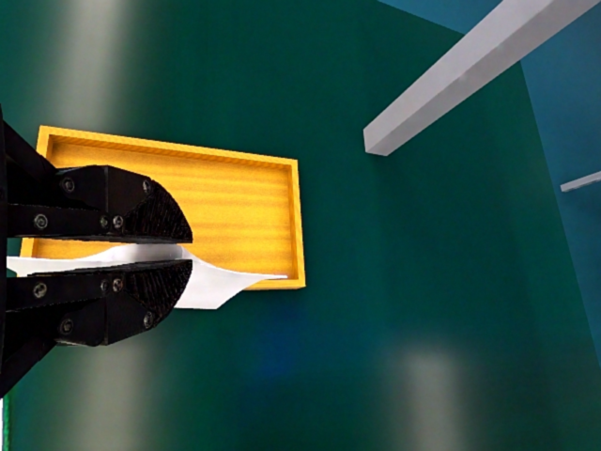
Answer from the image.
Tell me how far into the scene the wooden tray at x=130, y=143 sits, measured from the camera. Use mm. 364 mm
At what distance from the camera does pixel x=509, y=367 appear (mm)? 523 mm
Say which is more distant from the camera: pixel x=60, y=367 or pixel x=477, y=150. pixel x=477, y=150
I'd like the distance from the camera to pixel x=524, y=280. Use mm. 589 mm
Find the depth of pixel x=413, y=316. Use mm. 478 mm
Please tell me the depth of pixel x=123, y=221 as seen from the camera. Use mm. 129 mm
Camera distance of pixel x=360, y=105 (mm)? 546 mm
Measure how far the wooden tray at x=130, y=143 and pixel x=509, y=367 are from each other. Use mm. 601 mm
